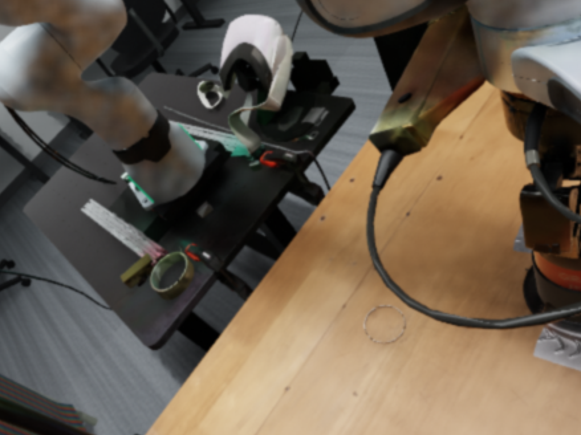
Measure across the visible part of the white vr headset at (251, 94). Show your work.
Physical span: about 24.3 cm
Edges: (245, 147), (262, 16)
Span in the image = sqrt((262 - 245)^2 + (147 - 16)^2) = 132 px
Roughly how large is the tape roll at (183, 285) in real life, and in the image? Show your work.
Physical span: about 7.9 cm
Edges: (156, 291), (188, 260)
Span in the image = sqrt((188 - 156)^2 + (291 - 260)^2) = 45 px
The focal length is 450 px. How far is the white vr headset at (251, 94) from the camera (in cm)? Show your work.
Distance = focal length * physical span / span in the image = 450 * 24.3 / 132 = 82.8 cm
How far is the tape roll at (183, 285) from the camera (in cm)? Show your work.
Distance = focal length * physical span / span in the image = 450 * 7.9 / 45 = 79.0 cm
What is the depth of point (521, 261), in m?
0.510
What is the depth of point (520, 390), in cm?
43.8
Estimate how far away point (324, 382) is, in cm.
54.8
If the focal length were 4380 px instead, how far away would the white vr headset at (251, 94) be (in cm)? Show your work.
Distance = focal length * physical span / span in the image = 4380 * 24.3 / 132 = 806.3 cm
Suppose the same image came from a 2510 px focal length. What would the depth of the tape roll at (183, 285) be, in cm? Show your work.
Distance = focal length * physical span / span in the image = 2510 * 7.9 / 45 = 440.6 cm
